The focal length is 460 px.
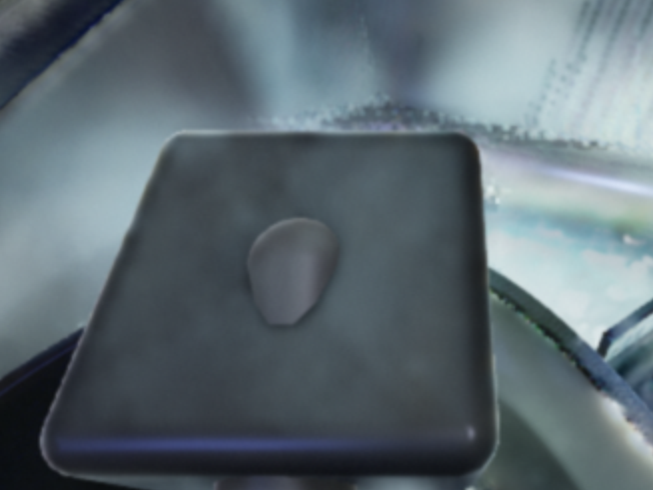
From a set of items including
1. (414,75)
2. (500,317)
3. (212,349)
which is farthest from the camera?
(414,75)

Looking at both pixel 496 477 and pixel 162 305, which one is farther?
pixel 496 477

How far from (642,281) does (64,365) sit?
234mm

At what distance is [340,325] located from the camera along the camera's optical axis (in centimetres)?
4.6

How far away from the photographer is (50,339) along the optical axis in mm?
215

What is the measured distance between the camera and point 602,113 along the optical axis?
20.9cm

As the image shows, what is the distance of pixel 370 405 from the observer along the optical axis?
41 mm

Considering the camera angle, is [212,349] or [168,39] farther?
[168,39]

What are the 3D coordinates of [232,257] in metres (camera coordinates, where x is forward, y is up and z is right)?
(0.053, -0.001, -0.009)

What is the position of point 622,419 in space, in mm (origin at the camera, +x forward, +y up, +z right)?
(89, -39, 65)

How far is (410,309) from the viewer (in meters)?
0.045

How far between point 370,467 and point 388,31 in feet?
0.815

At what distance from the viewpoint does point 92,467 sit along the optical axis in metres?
0.046

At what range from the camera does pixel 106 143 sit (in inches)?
8.49

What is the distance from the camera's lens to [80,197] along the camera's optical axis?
0.213 meters

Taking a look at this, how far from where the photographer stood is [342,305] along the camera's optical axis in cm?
4.7

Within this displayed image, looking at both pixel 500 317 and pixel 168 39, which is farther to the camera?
pixel 168 39

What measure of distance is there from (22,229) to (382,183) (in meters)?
0.183

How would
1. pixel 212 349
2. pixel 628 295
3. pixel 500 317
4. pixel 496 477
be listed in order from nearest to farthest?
pixel 212 349
pixel 500 317
pixel 496 477
pixel 628 295

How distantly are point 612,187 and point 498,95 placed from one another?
0.080 metres

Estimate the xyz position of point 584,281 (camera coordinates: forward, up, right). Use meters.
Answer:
(0.212, -0.018, 0.132)

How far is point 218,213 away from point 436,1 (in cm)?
20.8

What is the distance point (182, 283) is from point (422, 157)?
30 mm
